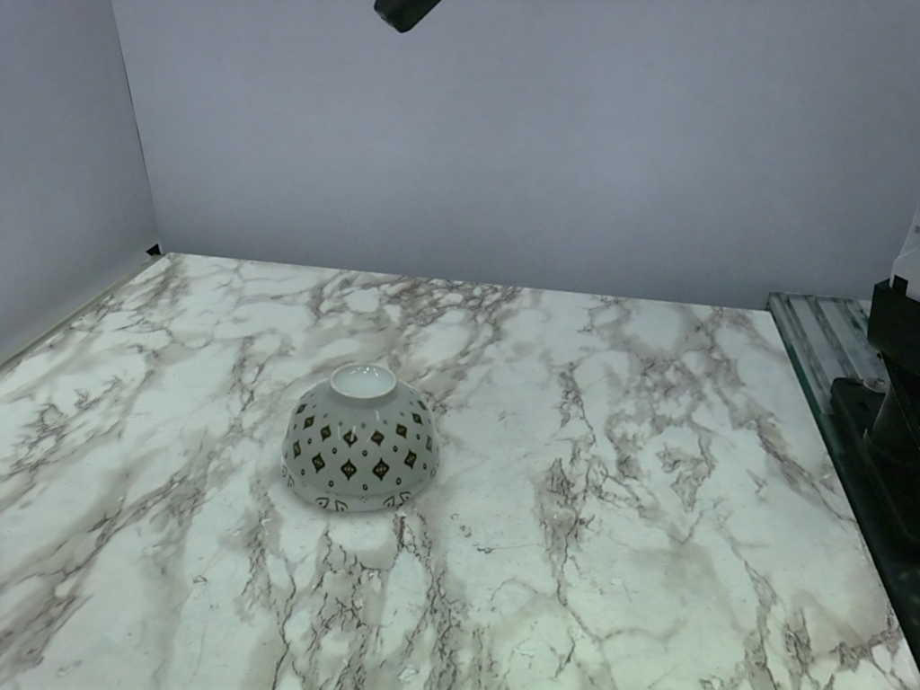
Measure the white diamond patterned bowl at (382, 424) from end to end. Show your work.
True span ~ 10.5 cm
Opposite edges: (300, 479), (420, 394)
Span in pixels = sqrt((420 - 300)**2 + (479 - 394)**2) = 147 px
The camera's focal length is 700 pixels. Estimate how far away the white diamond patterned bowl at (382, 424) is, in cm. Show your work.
Depth = focal length * true span / span in pixels = 700 * 10.5 / 147 = 50.0 cm
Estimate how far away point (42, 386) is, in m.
0.611
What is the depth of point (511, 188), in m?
0.803
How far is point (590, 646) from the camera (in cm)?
40.0
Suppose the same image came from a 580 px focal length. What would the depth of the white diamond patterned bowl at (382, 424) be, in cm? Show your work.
Depth = focal length * true span / span in pixels = 580 * 10.5 / 147 = 41.4 cm
